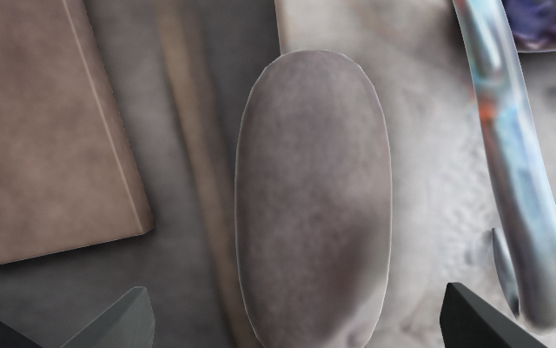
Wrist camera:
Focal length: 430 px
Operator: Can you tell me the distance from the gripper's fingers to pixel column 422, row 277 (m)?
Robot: I estimate 0.085 meters.
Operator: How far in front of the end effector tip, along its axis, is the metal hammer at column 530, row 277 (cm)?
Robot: About 2.0 centimeters, forward only.
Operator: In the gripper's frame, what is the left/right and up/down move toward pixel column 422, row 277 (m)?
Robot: It's 0.053 meters right and 0.042 meters down in the gripper's frame.
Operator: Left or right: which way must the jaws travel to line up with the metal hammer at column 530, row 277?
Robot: Right for the metal hammer at column 530, row 277.
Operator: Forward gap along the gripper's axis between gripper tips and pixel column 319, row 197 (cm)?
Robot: That'd be 4.1 centimeters.
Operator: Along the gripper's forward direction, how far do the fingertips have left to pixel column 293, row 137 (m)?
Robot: 0.050 meters from the fingertips.
